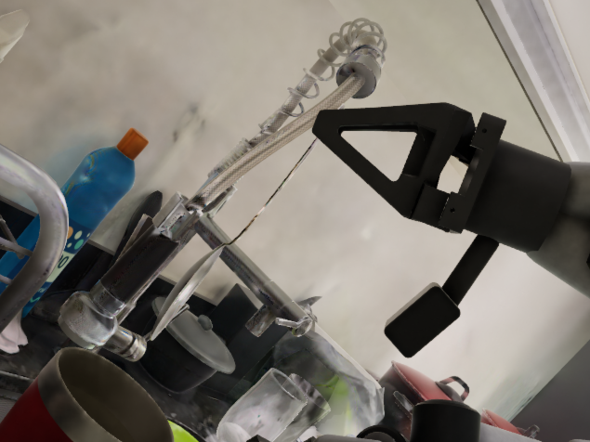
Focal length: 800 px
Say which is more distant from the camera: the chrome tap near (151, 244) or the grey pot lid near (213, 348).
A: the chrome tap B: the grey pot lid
B: the grey pot lid
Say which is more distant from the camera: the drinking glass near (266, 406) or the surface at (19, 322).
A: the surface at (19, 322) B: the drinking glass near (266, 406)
B: the drinking glass near (266, 406)
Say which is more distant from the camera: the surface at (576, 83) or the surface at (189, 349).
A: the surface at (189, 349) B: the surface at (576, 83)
A: the surface at (189, 349)
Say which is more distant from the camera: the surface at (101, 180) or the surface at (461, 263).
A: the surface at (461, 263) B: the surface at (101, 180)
B: the surface at (101, 180)
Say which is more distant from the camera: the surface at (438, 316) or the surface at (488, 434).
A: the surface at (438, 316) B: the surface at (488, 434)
B: the surface at (488, 434)
